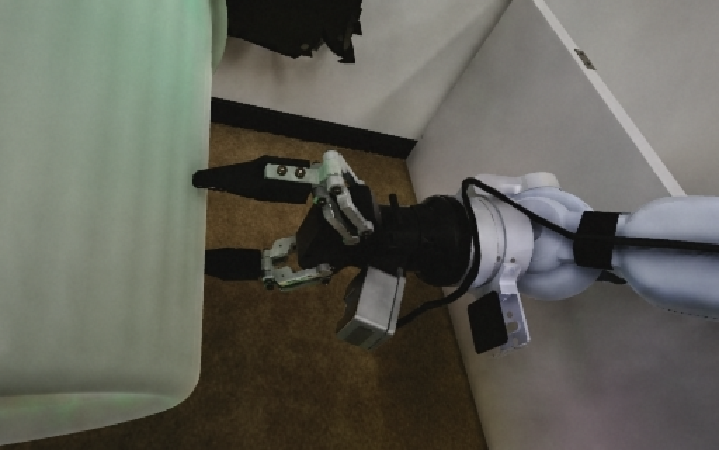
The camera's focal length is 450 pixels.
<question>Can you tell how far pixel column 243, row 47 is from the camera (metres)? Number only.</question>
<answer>0.723</answer>
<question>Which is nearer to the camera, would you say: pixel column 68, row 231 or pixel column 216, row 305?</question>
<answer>pixel column 68, row 231</answer>
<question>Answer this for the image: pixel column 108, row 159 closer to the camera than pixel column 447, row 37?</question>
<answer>yes</answer>
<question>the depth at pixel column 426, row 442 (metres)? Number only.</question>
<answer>0.621</answer>
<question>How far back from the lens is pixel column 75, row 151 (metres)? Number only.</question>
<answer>0.165</answer>
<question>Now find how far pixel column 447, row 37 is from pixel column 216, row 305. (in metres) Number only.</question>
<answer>0.569</answer>
